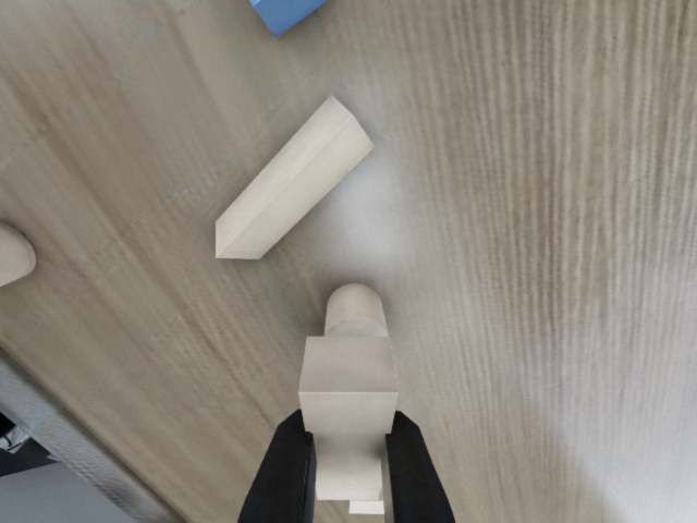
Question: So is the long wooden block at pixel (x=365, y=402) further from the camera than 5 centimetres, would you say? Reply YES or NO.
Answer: YES

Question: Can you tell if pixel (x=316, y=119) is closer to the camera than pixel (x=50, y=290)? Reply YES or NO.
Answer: YES

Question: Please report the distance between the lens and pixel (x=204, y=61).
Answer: 10.7 centimetres

